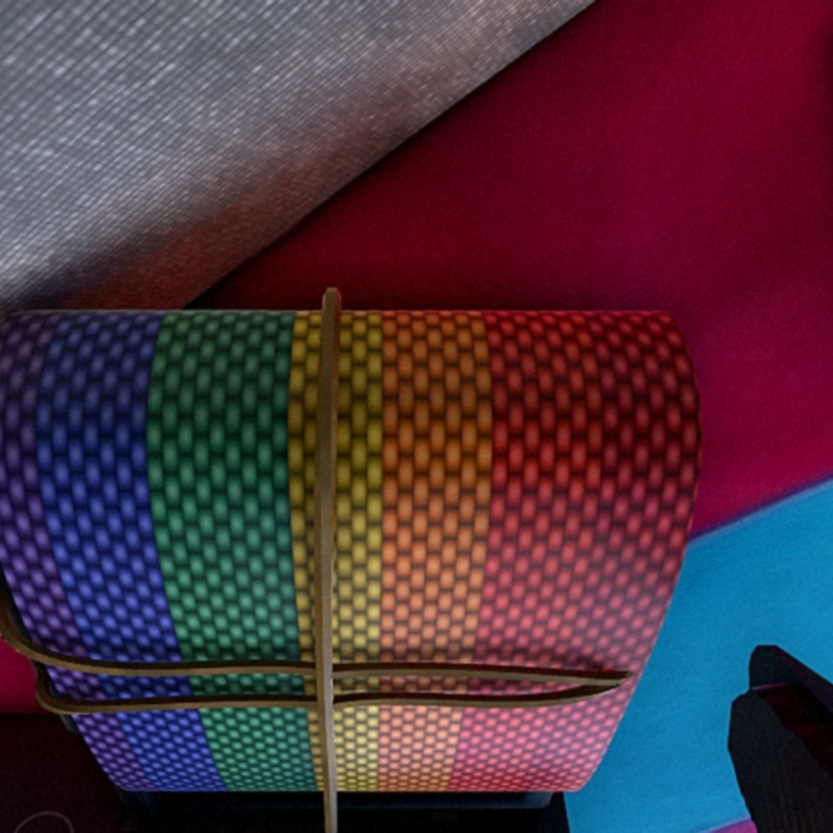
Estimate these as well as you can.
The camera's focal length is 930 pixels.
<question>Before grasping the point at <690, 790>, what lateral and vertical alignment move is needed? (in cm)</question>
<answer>right: 5.4 centimetres / down: 5.1 centimetres</answer>
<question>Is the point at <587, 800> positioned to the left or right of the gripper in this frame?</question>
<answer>right</answer>
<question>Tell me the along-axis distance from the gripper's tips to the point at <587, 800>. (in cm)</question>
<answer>3.0 centimetres</answer>
